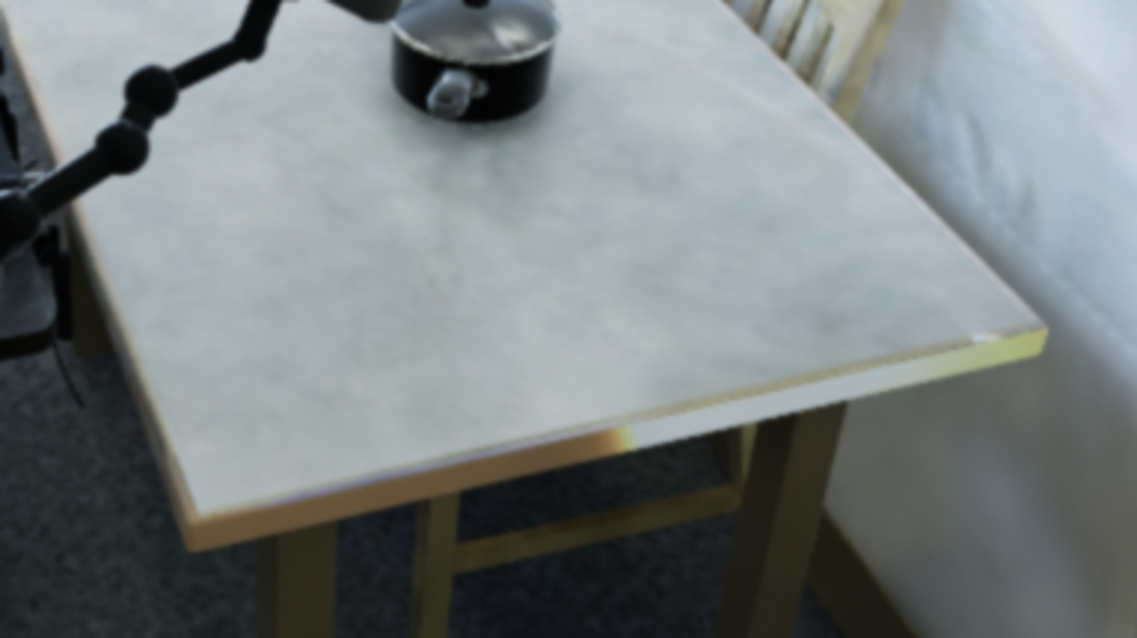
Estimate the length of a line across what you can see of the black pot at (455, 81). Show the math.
Physical span: about 15.7 cm
Opposite edges: (389, 76), (549, 87)
Span in the image = sqrt((549 - 389)^2 + (87 - 76)^2) = 160 px
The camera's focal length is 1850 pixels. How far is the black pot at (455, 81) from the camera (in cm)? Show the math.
Depth = focal length * physical span / span in the image = 1850 * 15.7 / 160 = 181.5 cm
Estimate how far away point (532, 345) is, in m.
1.533
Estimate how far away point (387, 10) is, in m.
1.126
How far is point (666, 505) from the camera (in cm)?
216.2
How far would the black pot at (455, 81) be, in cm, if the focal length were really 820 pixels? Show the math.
Depth = focal length * physical span / span in the image = 820 * 15.7 / 160 = 80.5 cm
